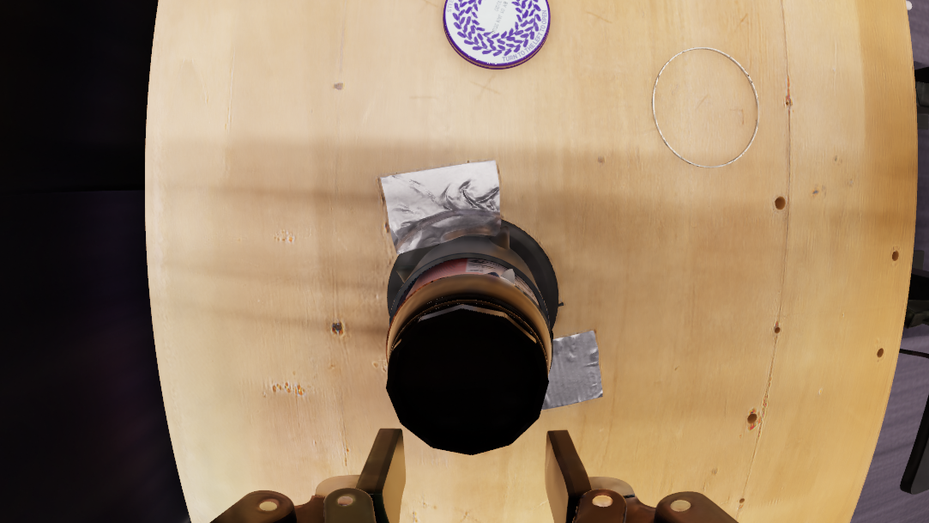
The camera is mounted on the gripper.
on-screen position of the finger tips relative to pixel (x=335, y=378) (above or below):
below
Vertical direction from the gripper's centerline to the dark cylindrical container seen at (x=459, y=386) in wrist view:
up
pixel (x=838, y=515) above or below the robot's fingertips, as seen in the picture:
below
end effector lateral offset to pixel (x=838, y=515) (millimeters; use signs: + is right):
+330
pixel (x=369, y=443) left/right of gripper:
left
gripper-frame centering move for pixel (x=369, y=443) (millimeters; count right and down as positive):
(-74, +93)
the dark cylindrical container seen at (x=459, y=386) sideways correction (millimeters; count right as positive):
-6
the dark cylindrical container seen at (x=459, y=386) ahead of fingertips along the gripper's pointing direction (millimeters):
32
